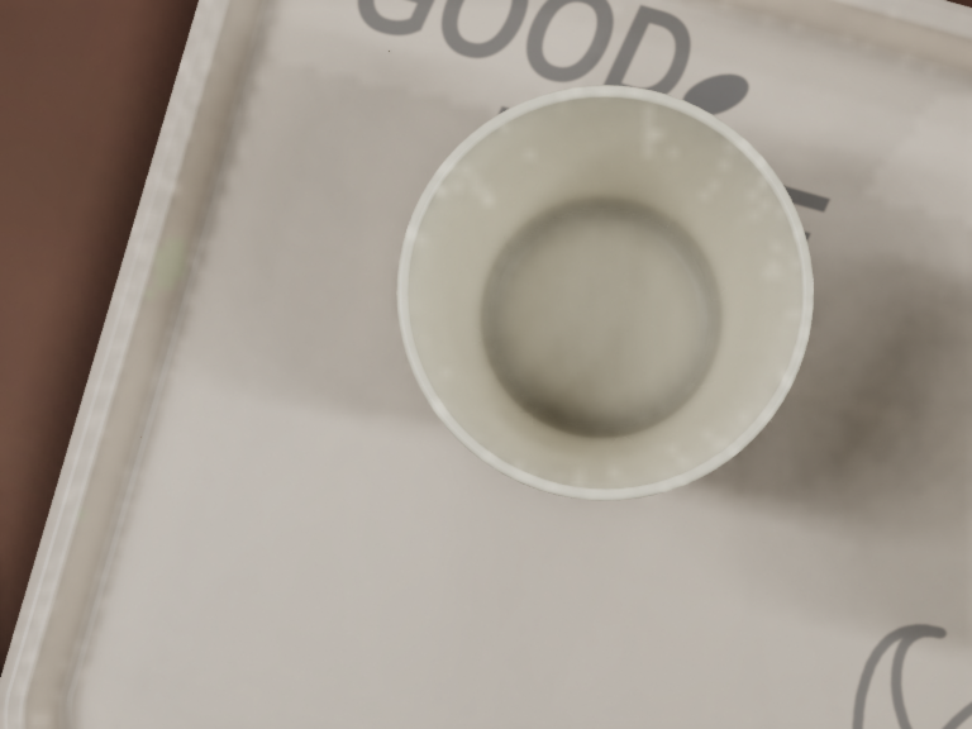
From the image, the width of the white cup at [533, 246] is estimated at 0.078 meters.
